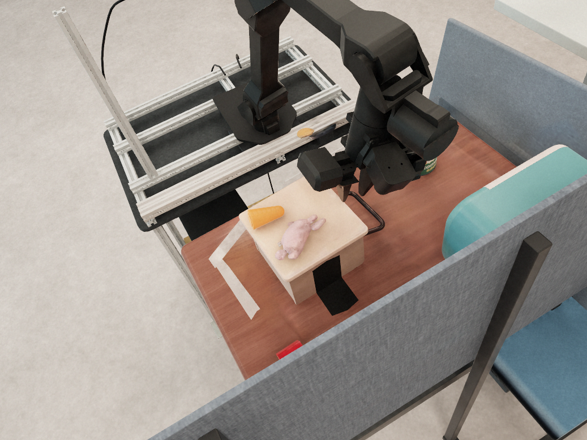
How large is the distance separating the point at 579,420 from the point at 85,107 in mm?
2278

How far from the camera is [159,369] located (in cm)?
150.2

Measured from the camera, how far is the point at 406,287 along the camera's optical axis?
19.01 inches

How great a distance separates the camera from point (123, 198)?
1.940 metres

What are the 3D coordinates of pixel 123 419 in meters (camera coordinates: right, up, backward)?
(-0.499, -0.585, -1.426)

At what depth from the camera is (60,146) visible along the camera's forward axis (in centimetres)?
219.0

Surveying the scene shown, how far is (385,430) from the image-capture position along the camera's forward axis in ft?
4.313

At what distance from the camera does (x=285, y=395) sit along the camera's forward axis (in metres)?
0.508

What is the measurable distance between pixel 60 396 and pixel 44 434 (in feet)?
0.359

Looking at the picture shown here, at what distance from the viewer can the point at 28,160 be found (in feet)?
7.103

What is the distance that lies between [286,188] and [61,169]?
1630 millimetres

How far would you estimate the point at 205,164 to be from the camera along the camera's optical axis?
1062mm

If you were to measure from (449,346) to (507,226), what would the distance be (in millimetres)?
258

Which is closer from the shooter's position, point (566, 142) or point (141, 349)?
point (566, 142)

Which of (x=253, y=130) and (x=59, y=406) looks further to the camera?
(x=59, y=406)

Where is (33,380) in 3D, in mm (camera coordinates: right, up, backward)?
(-828, -513, -1538)

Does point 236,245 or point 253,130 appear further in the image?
point 253,130
